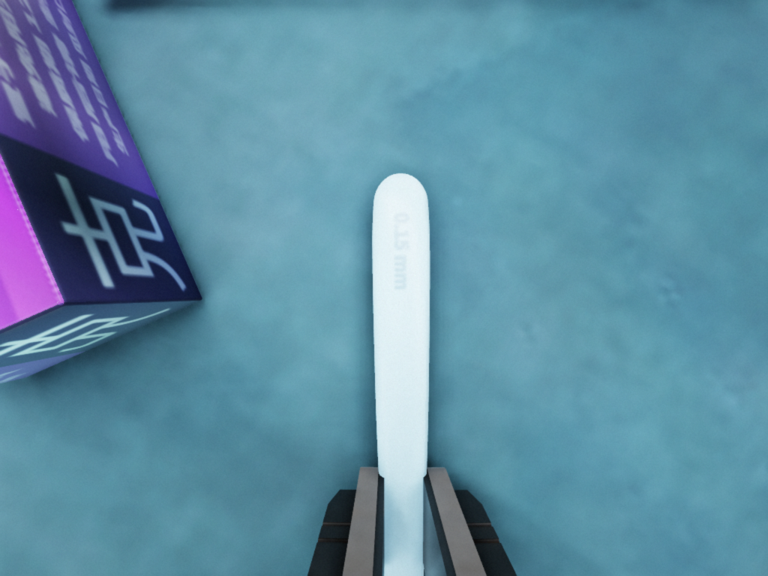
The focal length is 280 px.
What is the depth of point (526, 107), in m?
0.088
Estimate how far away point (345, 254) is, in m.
0.087
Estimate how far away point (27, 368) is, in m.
0.077
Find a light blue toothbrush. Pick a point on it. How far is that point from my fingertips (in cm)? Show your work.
Where the fingertips would meet: pixel (403, 521), depth ~ 7.0 cm
Light blue toothbrush: pixel (395, 465), depth ~ 7.0 cm
Forward = object depth - fingertip depth = 7.0 - 7.0 = 0.0 cm
Right of the fingertips ~ -0.2 cm
Down from the fingertips ~ -1.5 cm
Total distance = sqrt(forward**2 + right**2 + down**2) = sqrt(0.0**2 + (-0.2)**2 + (-1.5)**2) = 1.5 cm
